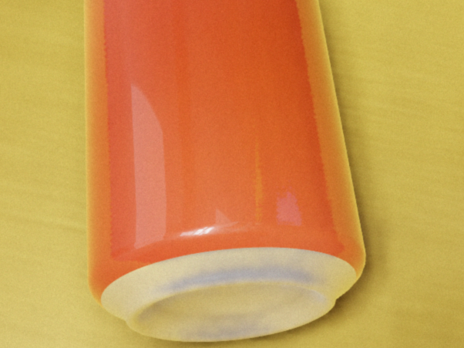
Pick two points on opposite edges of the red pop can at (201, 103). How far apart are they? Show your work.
Physical size ~ 6.1 cm
Edge pixels: (84, 106), (337, 101)
Size in the image = sqrt((337 - 84)**2 + (106 - 101)**2) = 253 px
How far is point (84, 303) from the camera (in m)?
0.22
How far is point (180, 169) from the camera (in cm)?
17.0
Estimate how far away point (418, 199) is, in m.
0.24
